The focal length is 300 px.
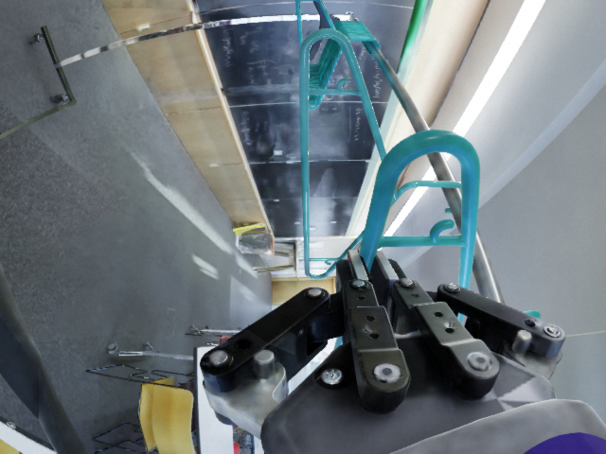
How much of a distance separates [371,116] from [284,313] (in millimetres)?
240

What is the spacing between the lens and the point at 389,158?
0.108 metres

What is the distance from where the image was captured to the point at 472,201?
120mm

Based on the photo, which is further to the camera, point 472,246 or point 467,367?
point 472,246

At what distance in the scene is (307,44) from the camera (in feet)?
0.730

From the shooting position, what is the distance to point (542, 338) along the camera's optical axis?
2.98 inches

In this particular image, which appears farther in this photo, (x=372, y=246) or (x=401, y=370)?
(x=372, y=246)

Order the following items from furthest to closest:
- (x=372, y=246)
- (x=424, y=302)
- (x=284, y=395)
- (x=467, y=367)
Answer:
(x=372, y=246) > (x=424, y=302) > (x=284, y=395) > (x=467, y=367)

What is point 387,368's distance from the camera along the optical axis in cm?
6.3

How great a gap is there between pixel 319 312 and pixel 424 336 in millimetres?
39

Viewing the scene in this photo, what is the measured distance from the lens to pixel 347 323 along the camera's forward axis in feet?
0.331

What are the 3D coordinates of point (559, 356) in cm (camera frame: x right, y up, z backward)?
(9.1, -4.6, -7.3)

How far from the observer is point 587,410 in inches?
1.08

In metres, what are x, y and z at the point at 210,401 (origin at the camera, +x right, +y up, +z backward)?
(-0.027, -0.052, -0.076)

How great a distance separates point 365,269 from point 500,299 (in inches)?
9.35

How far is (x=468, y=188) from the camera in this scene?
11.6 cm

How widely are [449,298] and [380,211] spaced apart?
46 mm

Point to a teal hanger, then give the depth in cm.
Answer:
[419,143], 10.1 cm
